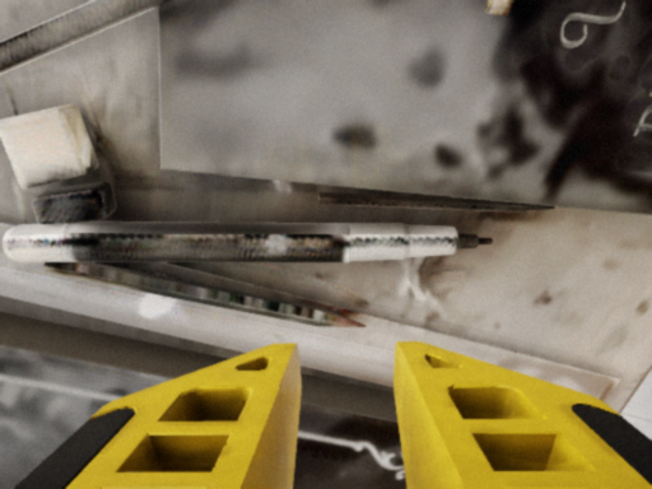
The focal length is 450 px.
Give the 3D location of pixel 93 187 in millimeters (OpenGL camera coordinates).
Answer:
(-73, 18, -143)

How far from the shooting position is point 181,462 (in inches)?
2.45

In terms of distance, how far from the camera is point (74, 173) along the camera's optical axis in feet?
0.460

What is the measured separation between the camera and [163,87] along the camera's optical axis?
0.123 meters

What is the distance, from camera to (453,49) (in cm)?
12.0

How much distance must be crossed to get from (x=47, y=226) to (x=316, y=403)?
111 mm

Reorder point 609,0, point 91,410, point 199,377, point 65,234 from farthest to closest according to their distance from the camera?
point 91,410, point 65,234, point 609,0, point 199,377

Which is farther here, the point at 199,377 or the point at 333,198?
the point at 333,198

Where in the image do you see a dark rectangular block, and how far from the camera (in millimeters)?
(89,200), 142 millimeters

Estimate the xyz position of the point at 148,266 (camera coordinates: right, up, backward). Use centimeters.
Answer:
(-6.3, -0.8, -16.2)

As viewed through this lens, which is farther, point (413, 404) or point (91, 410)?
point (91, 410)

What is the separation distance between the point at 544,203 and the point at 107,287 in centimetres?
15.1

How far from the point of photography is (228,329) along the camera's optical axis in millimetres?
173

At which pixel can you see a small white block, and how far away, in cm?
(52, 153), 13.7 cm

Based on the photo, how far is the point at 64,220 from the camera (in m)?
0.145

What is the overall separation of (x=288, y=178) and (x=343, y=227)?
0.087 feet

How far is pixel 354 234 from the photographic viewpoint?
0.147m

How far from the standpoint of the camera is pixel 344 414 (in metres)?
0.170

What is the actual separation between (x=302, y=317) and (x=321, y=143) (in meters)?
0.064
